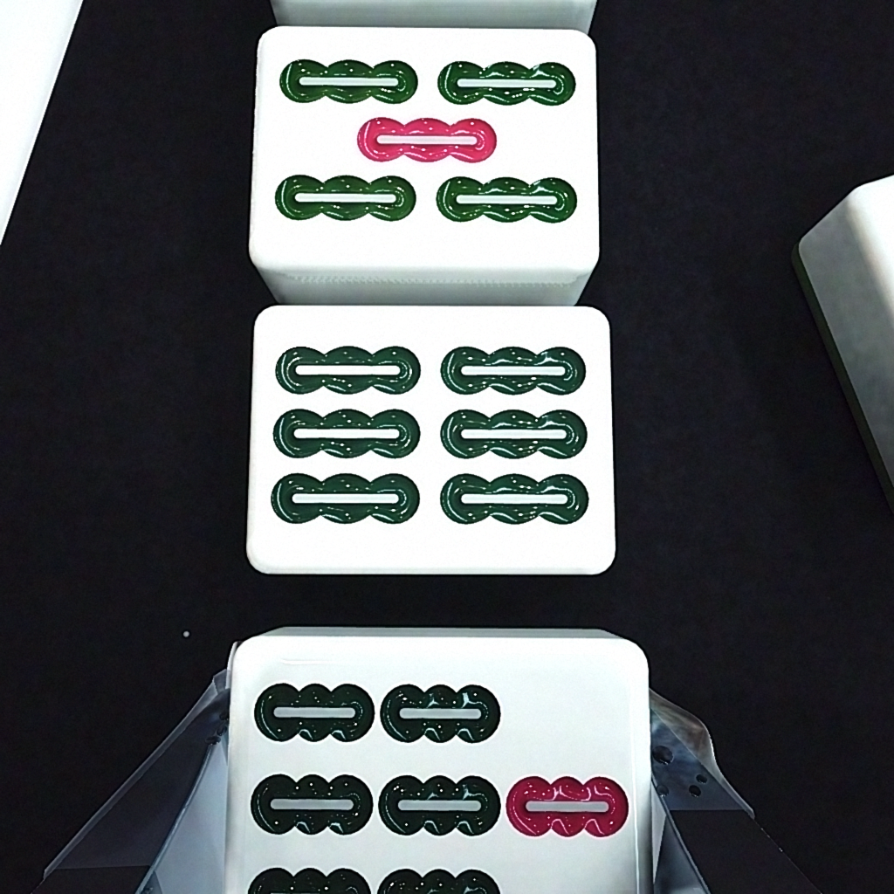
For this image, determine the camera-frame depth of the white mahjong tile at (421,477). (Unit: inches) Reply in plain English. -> The white mahjong tile at (421,477) has a depth from the camera of 4.0 inches.
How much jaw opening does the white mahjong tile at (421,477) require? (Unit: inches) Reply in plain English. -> Width-wise, the white mahjong tile at (421,477) comes in at 1.7 inches.
